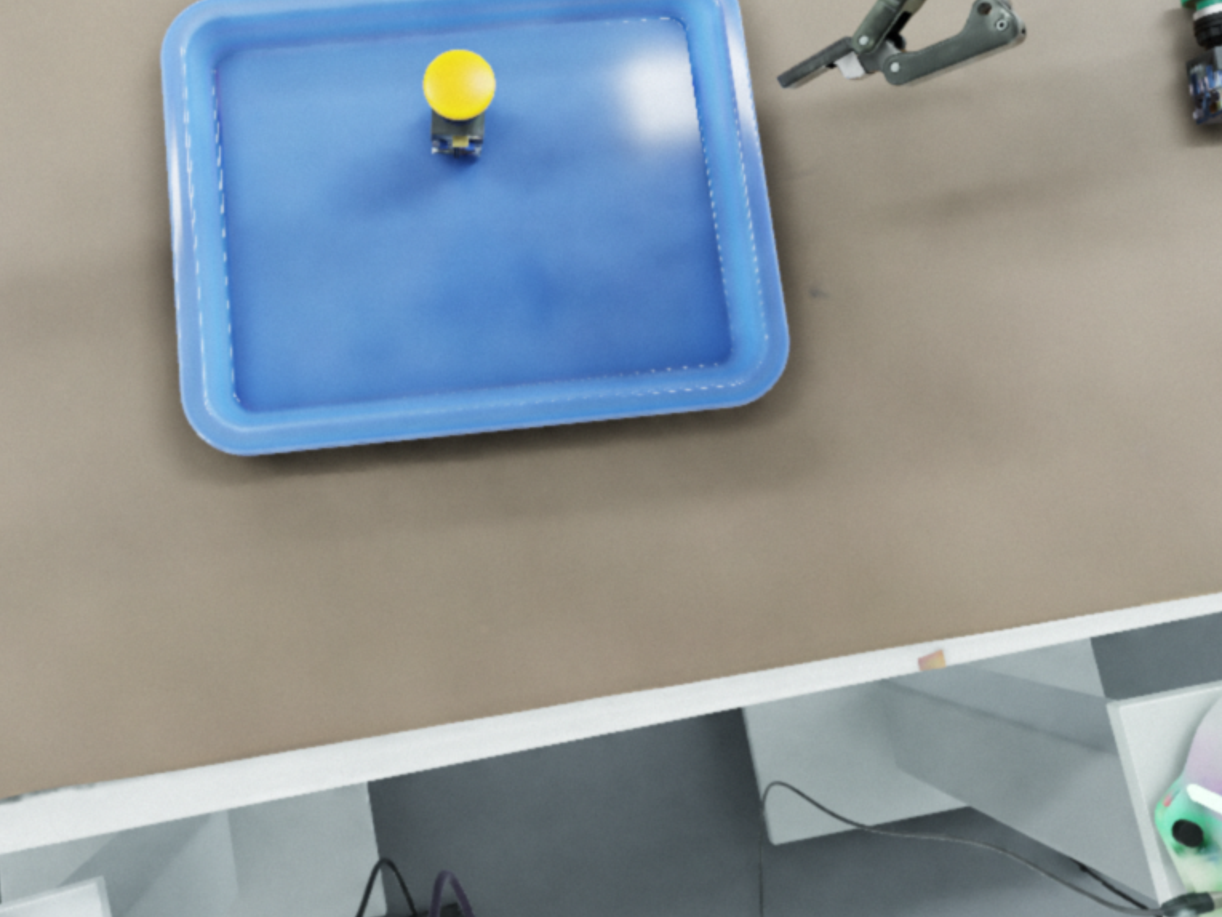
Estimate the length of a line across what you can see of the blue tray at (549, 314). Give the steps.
Actual size ≈ 33.2 cm
Opposite edges: (171, 231), (764, 172)
Size in pixels = √((764 − 171)² + (231 − 172)²) = 596 px
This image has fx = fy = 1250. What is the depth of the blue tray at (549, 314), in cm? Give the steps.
Distance from the camera = focal length × actual size / size in pixels = 1250 × 33.2 / 596 = 69.6 cm
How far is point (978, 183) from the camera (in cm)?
73.4
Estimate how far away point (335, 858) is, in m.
1.341
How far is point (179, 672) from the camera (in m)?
0.673
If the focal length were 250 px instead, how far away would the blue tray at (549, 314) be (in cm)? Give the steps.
Distance from the camera = focal length × actual size / size in pixels = 250 × 33.2 / 596 = 13.9 cm
